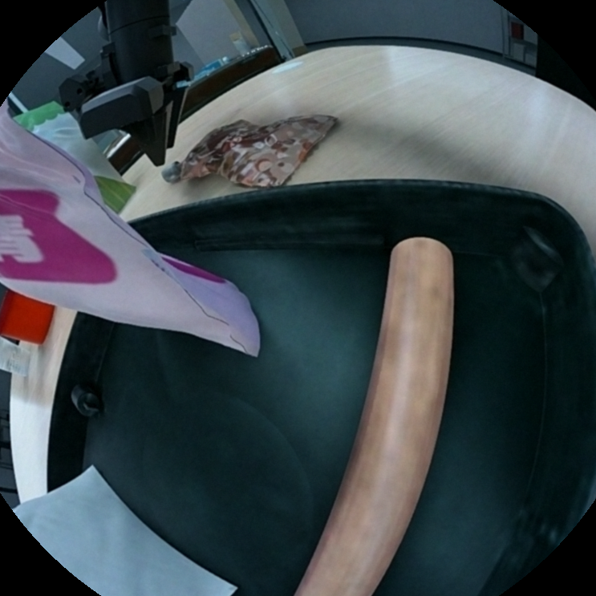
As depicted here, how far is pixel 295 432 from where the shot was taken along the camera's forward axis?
0.283 feet

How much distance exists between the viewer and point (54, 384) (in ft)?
0.613

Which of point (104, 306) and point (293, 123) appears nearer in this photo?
point (104, 306)

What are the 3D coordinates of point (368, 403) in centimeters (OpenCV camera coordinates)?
(2.0, 3.0, 6.4)

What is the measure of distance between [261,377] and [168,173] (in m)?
0.255

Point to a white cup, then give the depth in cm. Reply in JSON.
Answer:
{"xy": [26, 354], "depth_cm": 27.6}

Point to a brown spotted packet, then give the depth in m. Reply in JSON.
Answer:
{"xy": [248, 143], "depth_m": 0.175}

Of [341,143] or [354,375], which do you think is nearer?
[354,375]

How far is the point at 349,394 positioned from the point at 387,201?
7.4 centimetres

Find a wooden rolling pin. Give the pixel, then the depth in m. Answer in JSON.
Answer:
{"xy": [399, 424], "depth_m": 0.054}

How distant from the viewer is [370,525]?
43 millimetres

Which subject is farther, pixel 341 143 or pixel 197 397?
pixel 341 143

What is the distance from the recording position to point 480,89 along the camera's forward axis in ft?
0.495

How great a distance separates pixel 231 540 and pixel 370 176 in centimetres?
21.1

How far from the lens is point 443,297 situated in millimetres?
65

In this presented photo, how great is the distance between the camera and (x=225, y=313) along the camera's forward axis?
0.091m

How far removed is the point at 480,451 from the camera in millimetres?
57

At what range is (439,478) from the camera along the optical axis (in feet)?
0.195

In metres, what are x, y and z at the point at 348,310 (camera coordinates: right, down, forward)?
(0.021, 0.005, 0.099)

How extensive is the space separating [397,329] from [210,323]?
0.209 feet
